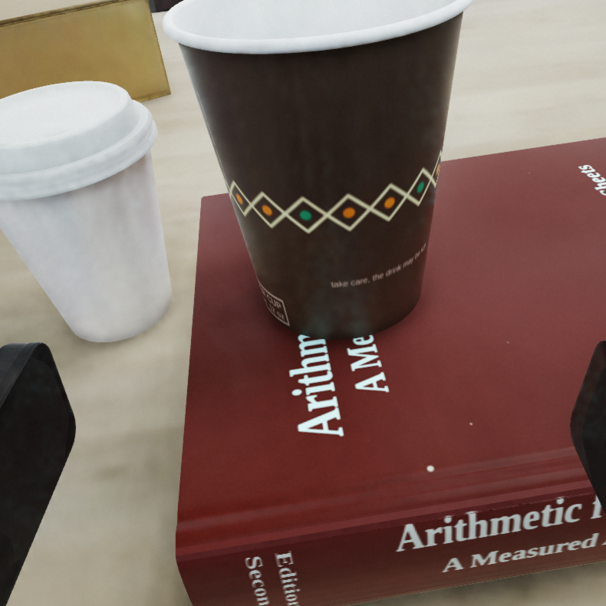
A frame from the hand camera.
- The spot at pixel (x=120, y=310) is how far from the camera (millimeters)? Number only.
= 271
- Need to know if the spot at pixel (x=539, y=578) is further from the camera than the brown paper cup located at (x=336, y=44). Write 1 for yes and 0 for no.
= 1
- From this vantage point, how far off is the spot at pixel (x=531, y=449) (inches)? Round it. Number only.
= 7
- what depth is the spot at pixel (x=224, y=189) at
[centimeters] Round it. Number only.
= 39
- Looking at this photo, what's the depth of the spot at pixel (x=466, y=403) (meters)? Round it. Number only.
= 0.18
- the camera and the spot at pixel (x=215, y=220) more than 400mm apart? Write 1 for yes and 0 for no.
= 0
